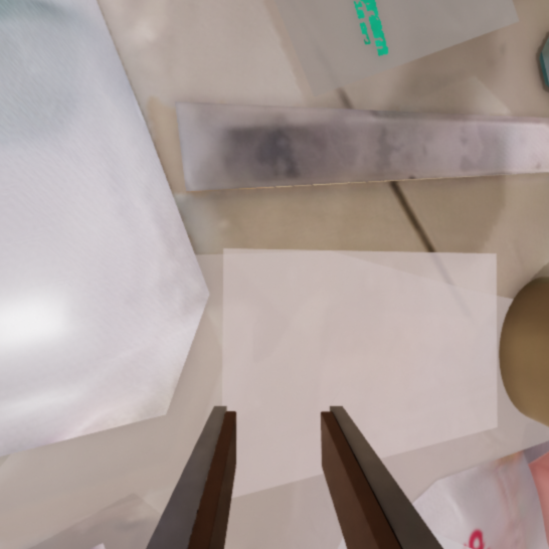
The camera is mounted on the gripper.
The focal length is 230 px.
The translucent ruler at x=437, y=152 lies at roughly 13 cm from the camera.
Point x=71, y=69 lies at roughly 7 cm from the camera.
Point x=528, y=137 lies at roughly 15 cm from the camera.
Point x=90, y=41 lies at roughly 7 cm from the camera.
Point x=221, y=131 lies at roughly 9 cm from the camera.
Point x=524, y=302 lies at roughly 15 cm from the camera.
